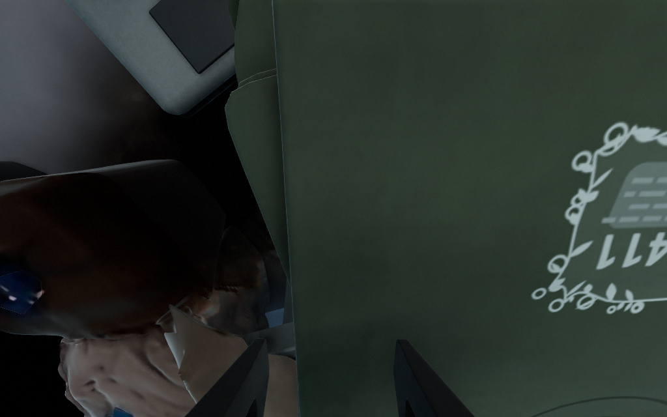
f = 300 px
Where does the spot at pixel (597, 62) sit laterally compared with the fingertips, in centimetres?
7.2 cm to the right
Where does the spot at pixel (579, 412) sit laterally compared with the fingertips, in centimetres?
12.0 cm to the right
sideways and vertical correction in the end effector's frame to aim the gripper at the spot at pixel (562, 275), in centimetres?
8.3 cm to the right, 1.1 cm up
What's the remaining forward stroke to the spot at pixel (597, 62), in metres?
0.023 m
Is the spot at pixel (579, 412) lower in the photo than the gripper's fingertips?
yes
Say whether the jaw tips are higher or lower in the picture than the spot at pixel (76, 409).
higher
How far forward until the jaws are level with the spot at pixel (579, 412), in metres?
0.029 m
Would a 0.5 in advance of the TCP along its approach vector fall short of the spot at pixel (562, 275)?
yes
